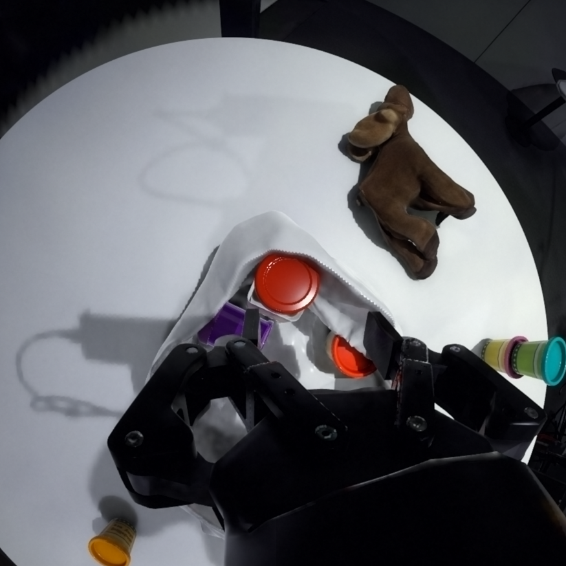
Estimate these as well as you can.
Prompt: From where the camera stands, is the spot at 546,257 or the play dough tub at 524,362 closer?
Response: play dough tub at 524,362

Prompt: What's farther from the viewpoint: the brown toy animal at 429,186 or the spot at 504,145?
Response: spot at 504,145

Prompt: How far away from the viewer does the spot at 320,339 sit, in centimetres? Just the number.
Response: 30.5

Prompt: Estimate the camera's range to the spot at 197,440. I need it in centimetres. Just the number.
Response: 24.9

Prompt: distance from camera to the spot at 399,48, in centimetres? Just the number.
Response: 126.8

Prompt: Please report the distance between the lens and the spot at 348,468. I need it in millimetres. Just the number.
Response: 65

